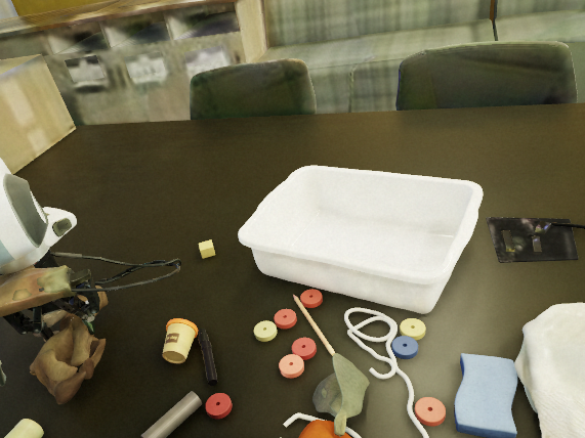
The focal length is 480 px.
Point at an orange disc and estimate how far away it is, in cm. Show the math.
Position in the image: (294, 361)
Edges: (279, 369), (303, 363)
Size in pixels = √((303 - 279)² + (369 - 363)²) = 25 px
True size ≈ 3.6 cm
Distance = focal length × true size / size in pixels = 480 × 3.6 / 25 = 69.1 cm
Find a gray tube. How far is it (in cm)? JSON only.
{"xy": [169, 425], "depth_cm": 65.0}
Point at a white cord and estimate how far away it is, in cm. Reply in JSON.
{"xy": [385, 318], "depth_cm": 73.9}
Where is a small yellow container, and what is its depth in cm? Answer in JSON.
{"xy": [27, 437], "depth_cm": 66.1}
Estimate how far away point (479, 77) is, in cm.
129.7
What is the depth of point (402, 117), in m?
1.34
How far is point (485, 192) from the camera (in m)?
0.98
